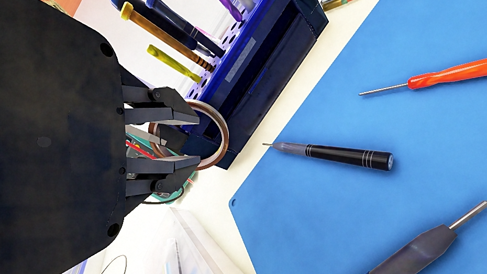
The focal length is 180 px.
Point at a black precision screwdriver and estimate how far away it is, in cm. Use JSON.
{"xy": [338, 152], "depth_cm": 13.8}
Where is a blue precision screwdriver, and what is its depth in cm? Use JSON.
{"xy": [423, 244], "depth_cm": 8.9}
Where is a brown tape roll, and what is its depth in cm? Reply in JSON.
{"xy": [199, 107], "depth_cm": 19.1}
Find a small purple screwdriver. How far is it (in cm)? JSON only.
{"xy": [234, 10], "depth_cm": 18.5}
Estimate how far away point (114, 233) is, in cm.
6.8
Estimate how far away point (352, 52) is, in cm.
18.5
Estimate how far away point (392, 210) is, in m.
0.111
